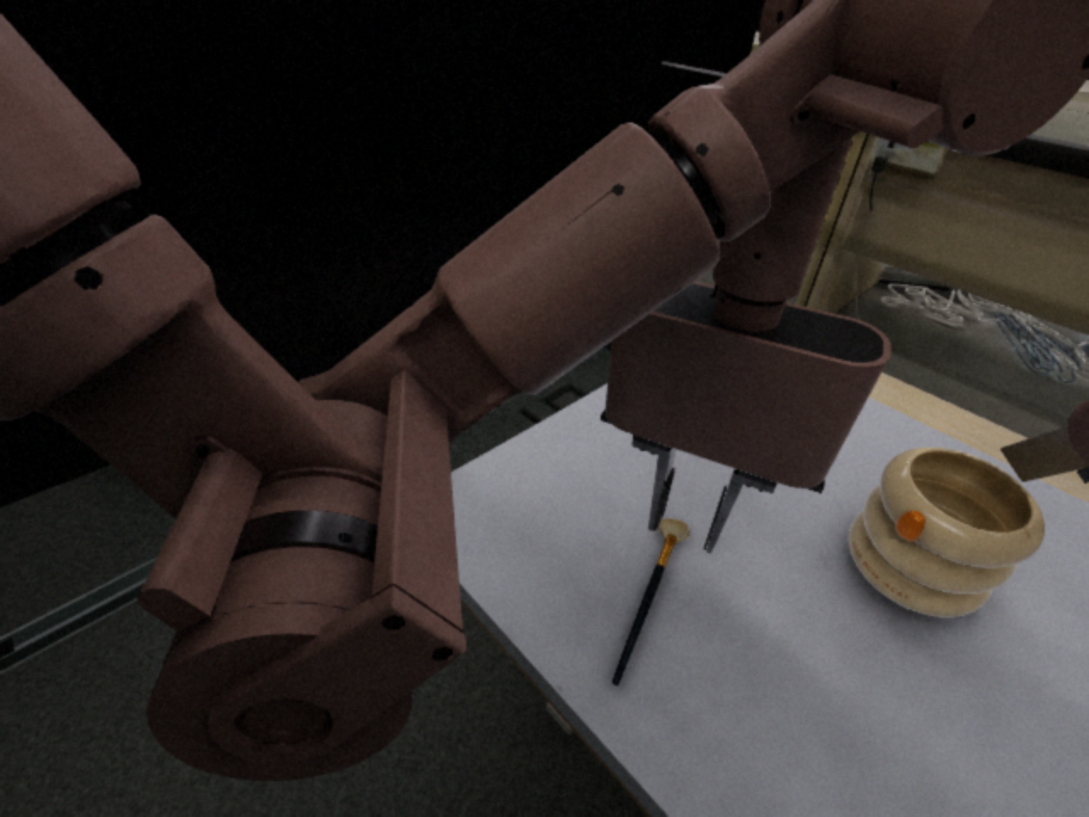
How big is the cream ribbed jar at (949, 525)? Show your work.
Physical size ≈ 13.1 cm
Edge pixels: (903, 605), (988, 462)
Size in pixels = sqrt((988 - 903)^2 + (605 - 462)^2) = 166 px
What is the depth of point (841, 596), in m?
0.456
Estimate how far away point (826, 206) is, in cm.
27.0
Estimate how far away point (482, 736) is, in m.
0.952
